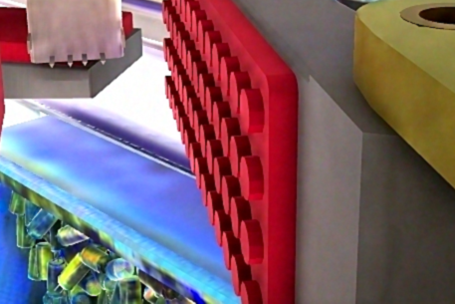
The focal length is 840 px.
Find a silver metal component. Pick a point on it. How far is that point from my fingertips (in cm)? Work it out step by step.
Where the fingertips would meet: pixel (80, 35), depth ≈ 10.9 cm
Silver metal component: pixel (57, 6), depth ≈ 11.6 cm
Forward = object depth − fingertip depth = 11.6 − 10.9 = 0.7 cm
Right of the fingertips ≈ -0.3 cm
Down from the fingertips ≈ -0.4 cm
Distance = √(forward² + right² + down²) = √(0.7² + (-0.3)² + (-0.4)²) = 0.9 cm
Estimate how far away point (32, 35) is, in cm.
11.7
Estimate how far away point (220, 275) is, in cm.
18.4
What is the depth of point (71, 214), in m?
0.211
